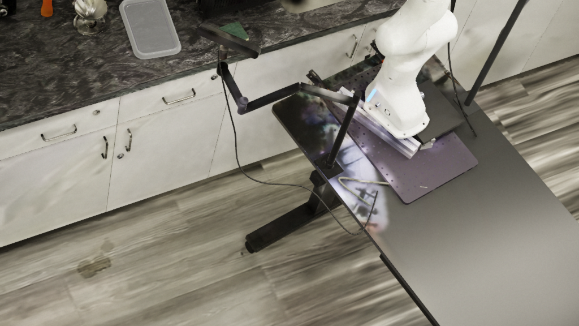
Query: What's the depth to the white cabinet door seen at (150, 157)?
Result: That's 4.12 m.
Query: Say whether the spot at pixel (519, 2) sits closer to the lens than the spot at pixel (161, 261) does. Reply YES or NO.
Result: YES
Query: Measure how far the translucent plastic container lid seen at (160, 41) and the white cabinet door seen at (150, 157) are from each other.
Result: 0.50 m
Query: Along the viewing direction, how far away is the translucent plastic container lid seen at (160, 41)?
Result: 3.78 m or so.
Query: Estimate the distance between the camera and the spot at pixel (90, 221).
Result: 4.39 m.
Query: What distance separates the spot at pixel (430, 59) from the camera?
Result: 4.00 m, roughly.
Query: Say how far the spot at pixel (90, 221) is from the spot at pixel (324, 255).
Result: Straight line: 0.86 m.
